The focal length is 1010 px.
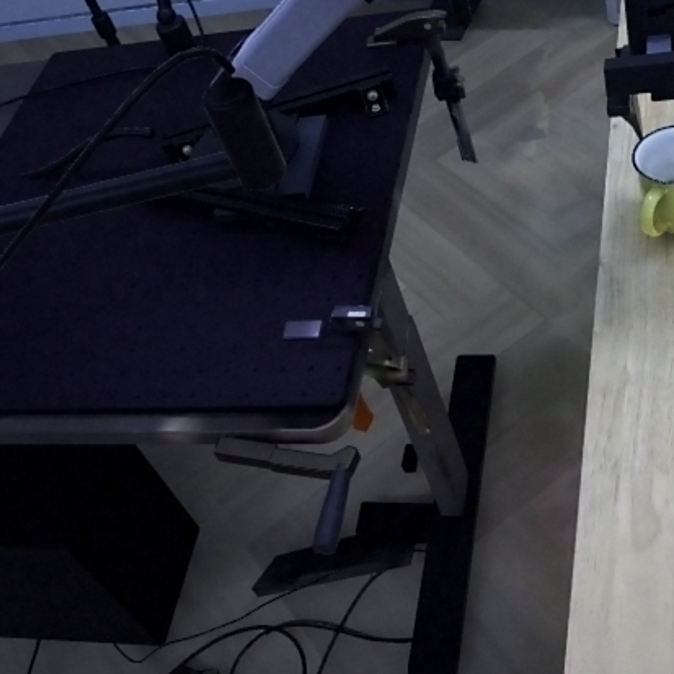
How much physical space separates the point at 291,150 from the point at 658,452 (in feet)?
1.774

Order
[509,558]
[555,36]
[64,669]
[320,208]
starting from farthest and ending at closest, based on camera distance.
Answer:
[555,36], [64,669], [509,558], [320,208]

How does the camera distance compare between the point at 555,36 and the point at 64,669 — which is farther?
the point at 555,36

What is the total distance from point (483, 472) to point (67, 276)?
2.883 ft

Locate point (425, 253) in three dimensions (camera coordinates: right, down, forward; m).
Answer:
(0.192, -0.182, 2.171)

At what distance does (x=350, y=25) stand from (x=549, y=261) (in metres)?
0.846

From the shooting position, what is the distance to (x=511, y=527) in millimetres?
1703

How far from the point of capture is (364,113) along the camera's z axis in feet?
4.053

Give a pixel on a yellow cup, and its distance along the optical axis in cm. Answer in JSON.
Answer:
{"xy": [660, 164], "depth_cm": 110.3}

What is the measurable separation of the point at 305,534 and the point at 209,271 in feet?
2.659

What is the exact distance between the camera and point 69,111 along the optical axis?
142.7 cm

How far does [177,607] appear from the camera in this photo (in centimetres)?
180.7

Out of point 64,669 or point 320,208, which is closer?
point 320,208

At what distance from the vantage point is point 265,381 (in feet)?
3.305

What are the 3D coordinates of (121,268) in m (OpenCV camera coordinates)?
(-0.247, -0.080, 1.178)

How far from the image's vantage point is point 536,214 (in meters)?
2.146

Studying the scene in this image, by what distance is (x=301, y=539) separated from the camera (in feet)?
5.958

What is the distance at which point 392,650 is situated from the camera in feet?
5.367
